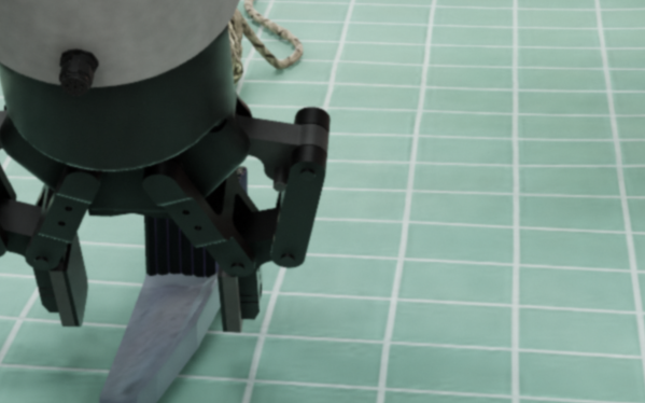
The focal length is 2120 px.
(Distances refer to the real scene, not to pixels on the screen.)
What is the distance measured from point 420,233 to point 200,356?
14.8 cm

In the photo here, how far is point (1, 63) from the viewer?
25.10 inches

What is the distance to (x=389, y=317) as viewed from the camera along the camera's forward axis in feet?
2.699

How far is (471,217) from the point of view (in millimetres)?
918

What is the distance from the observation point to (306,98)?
1.077 meters

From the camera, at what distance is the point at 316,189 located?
0.711 metres

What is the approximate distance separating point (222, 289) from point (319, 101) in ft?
1.063

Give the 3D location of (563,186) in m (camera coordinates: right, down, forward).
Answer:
(0.109, -0.007, 0.952)

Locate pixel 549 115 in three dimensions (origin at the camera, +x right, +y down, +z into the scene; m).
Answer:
(0.113, -0.042, 1.052)

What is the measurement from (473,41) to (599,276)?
0.336 m

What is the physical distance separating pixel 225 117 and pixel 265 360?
13.1 centimetres

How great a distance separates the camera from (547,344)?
80.1cm

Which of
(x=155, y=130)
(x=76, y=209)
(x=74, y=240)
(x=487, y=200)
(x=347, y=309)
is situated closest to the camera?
(x=155, y=130)

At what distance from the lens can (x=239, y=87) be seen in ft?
3.586

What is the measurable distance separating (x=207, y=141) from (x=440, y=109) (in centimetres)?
37.8

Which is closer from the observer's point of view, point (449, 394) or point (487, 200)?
point (449, 394)

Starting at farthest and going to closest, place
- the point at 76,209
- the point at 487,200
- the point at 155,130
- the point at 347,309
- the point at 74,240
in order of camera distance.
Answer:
the point at 487,200, the point at 347,309, the point at 74,240, the point at 76,209, the point at 155,130

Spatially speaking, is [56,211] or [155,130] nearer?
[155,130]

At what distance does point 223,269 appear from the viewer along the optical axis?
0.749 metres

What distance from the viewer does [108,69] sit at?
625mm

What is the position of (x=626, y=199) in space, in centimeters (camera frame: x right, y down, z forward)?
(13.4, -0.1, 93.6)

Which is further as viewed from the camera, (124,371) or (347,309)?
(347,309)

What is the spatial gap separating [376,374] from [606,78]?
0.378m
